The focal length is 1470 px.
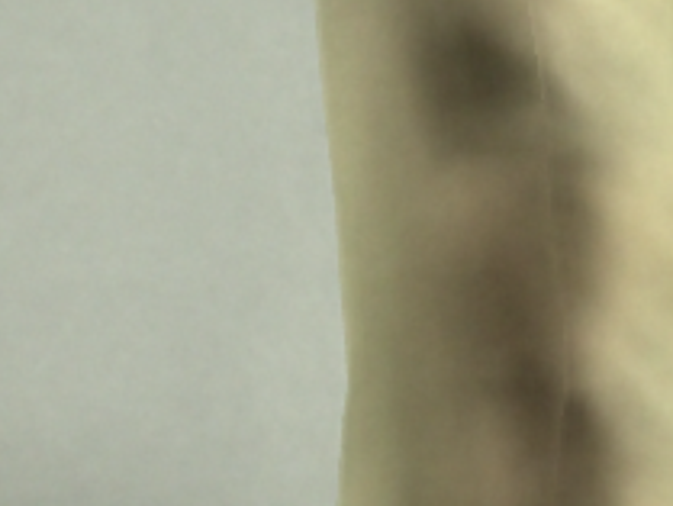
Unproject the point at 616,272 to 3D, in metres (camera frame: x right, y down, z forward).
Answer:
(0.024, 0.002, 0.126)

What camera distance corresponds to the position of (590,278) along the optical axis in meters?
0.13

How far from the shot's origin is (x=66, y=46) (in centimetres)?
41.2

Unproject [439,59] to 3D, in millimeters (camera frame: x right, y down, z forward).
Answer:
(9, -18, 134)

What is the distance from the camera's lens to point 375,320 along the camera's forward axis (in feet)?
0.44

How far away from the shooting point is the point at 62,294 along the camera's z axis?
0.41m

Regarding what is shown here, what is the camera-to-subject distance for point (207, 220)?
1.339 feet

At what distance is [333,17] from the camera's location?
0.14 m

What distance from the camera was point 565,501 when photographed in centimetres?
12.2

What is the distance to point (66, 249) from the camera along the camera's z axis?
0.41m

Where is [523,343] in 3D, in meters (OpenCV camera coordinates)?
(0.016, 0.008, 0.127)

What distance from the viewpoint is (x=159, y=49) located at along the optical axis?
0.41 metres
